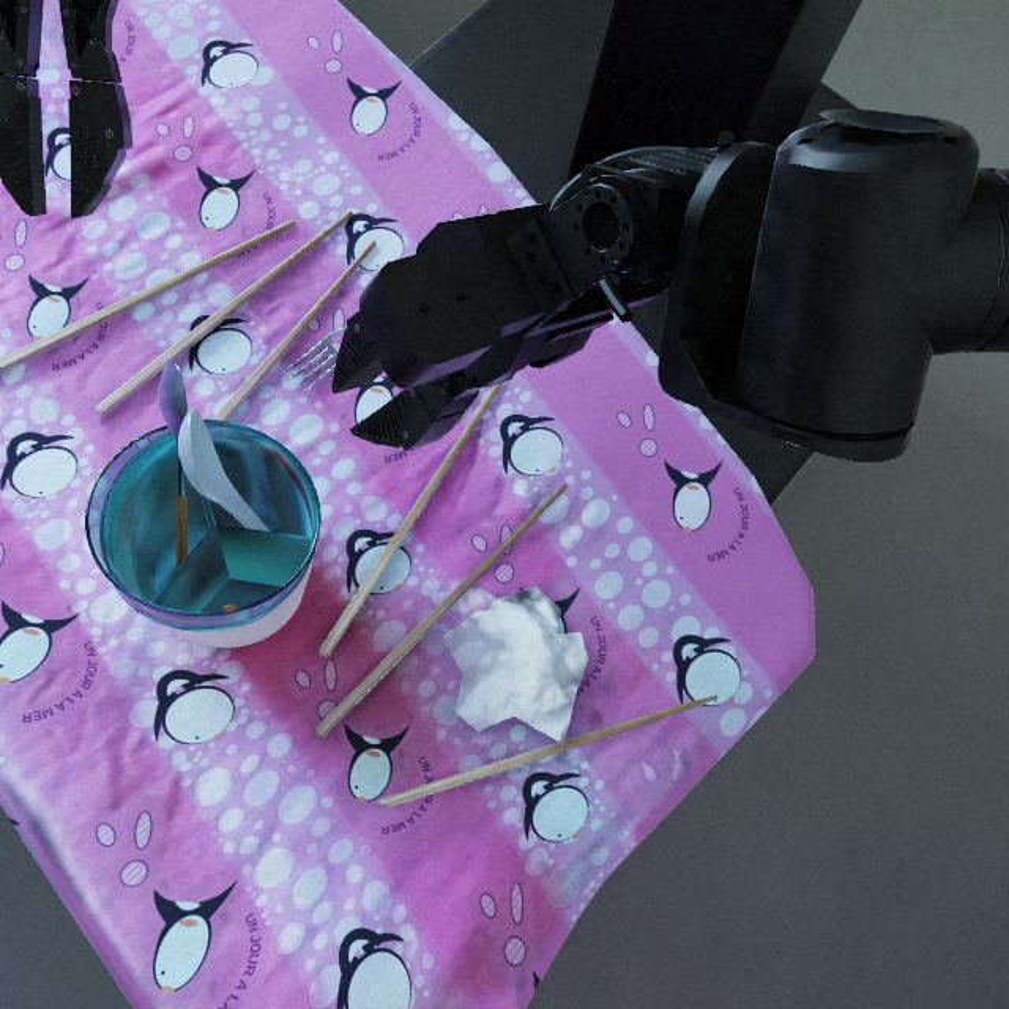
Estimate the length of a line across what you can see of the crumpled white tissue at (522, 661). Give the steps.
Physical size ≈ 8.8 cm
Edges: (451, 652), (584, 669)
Apparent size = √((584 − 451)² + (669 − 652)²) = 134 px
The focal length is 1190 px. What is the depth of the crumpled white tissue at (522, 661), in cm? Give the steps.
Depth = focal length × physical size / apparent size = 1190 × 8.8 / 134 = 78.1 cm
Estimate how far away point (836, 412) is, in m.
0.471
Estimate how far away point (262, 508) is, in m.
0.789
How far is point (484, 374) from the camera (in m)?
0.588
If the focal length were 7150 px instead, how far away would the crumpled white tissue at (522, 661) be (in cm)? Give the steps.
Depth = focal length × physical size / apparent size = 7150 × 8.8 / 134 = 469.6 cm
